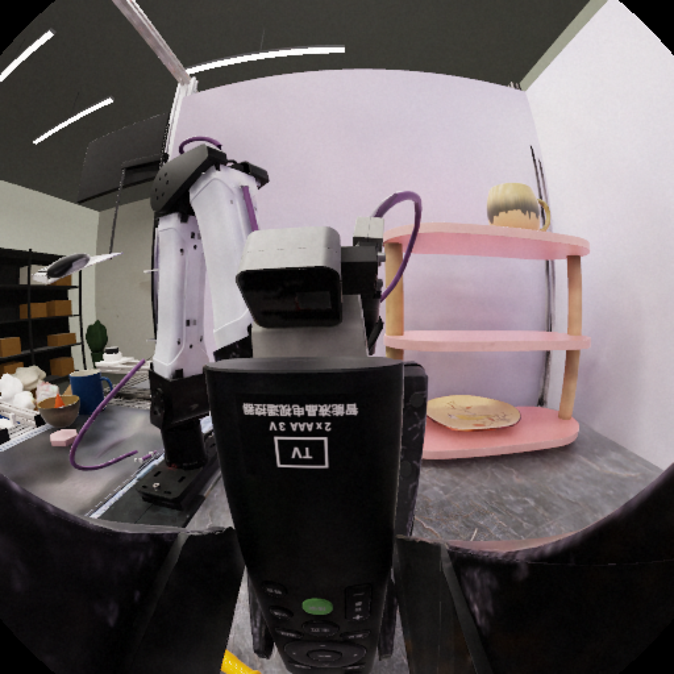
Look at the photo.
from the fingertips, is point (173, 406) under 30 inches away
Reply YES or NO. YES
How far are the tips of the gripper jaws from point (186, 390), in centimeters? approximately 31.6 centimeters
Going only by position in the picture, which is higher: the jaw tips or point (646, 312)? point (646, 312)
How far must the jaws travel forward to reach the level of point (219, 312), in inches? approximately 7.7 inches
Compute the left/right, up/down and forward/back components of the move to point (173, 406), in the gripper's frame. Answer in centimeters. left 18.9 centimeters, down 5.9 centimeters and forward 24.1 centimeters
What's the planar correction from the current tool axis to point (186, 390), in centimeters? left 17.7 centimeters and down 4.3 centimeters
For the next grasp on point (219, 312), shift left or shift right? left
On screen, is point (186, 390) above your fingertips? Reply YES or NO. YES
